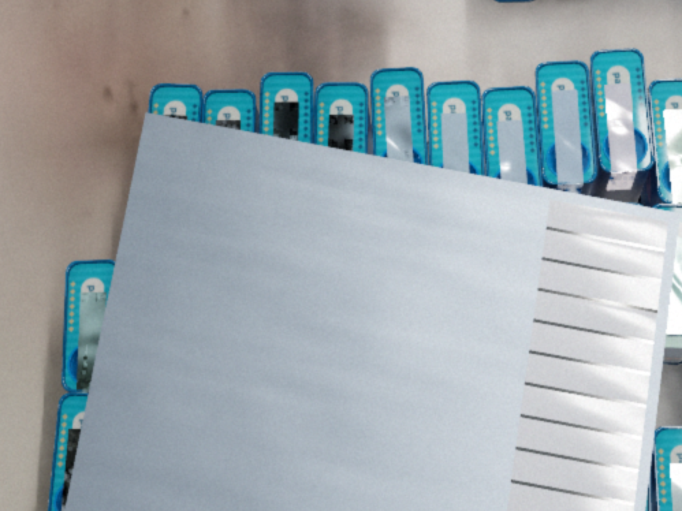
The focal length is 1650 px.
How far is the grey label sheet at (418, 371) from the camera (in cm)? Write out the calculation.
Physical size ≈ 33.6 cm
Edge pixels: (105, 313), (655, 416)
Size in the image = √((655 - 105)² + (416 - 313)²) = 560 px
Distance from the camera = focal length · physical size / size in the image = 1650 · 33.6 / 560 = 99.0 cm
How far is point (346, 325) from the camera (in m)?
0.995
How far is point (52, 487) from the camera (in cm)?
97.5
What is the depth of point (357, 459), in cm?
97.0
